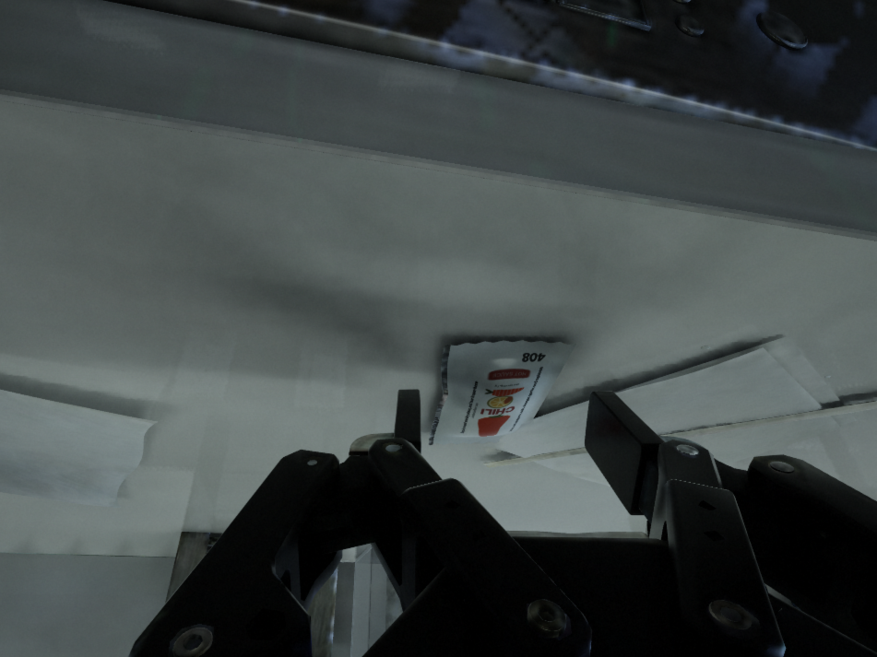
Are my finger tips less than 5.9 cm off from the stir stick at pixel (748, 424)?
no

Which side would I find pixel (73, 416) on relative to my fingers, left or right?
left

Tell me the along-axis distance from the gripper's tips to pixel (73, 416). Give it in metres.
approx. 0.027 m

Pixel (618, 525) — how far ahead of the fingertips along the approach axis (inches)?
approx. 7.9 in

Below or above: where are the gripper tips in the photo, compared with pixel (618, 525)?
above

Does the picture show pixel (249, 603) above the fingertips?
no

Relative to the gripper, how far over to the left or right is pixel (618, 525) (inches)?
right 5.8 in

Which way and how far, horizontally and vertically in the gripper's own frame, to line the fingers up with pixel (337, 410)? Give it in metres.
left 0.062 m, then down 0.018 m

